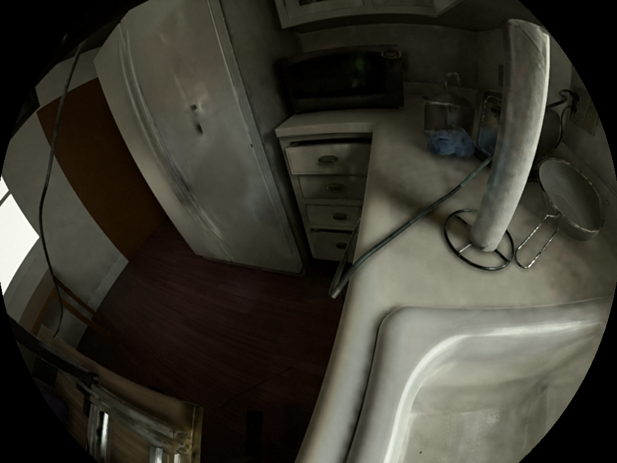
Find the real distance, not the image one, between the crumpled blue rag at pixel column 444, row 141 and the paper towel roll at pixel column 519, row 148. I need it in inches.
12 inches

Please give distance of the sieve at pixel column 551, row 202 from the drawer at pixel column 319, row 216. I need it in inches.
38 inches

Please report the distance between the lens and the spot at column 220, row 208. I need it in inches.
41 inches

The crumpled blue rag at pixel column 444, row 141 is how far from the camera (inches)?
16 inches

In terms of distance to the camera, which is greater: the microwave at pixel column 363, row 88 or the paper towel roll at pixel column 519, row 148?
The microwave

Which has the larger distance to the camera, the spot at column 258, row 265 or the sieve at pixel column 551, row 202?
The spot at column 258, row 265

